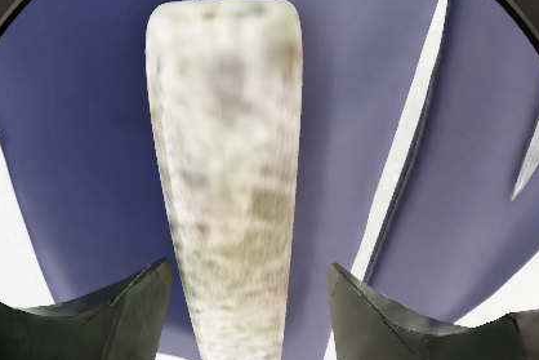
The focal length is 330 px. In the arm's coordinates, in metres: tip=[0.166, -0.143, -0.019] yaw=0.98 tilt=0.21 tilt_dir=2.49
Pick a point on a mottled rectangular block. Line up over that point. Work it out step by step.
Mottled rectangular block: pixel (221, 56)
Going straight down, the gripper lands at: (251, 212)
Offset right in the picture ≈ -0.008 m
Offset up in the picture ≈ 0.086 m
Picture right, in the arm's axes = (cos(yaw), sin(yaw)) = (cos(0.98), sin(0.98)) = (0.557, 0.830)
Picture up, in the arm's axes = (-sin(yaw), cos(yaw)) = (-0.830, 0.557)
Move = offset right × picture right + offset up × picture up = -0.008 × (0.557, 0.830) + 0.086 × (-0.830, 0.557) = (-0.076, 0.041) m
New position = tip + move = (0.166, -0.143) + (-0.076, 0.041) = (0.090, -0.102) m
Length of the move = √((-0.076)² + 0.041²) = 0.086 m
Lined up before moving (within 0.02 m)? 0.086 ≥ 0.02, so no
